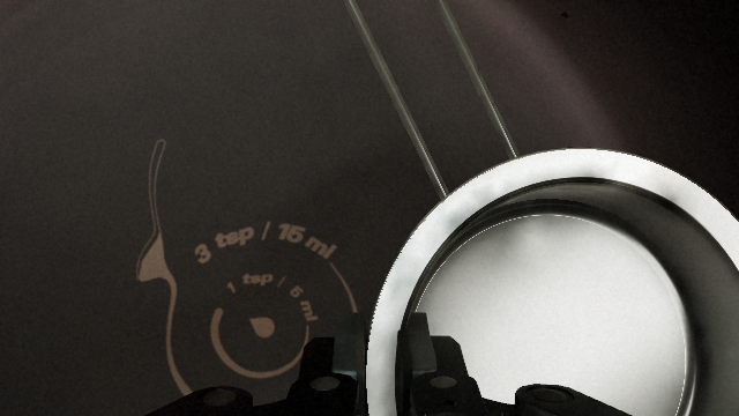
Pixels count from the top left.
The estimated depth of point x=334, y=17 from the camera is 25.1 centimeters.
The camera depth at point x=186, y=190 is 24.1 centimeters.
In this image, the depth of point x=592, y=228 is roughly 21.1 centimeters.
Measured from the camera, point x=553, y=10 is 25.4 centimeters away.
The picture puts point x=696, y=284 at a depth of 20.9 centimeters.
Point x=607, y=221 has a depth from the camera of 21.2 centimeters.
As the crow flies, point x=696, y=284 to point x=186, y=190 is 14.3 centimeters.
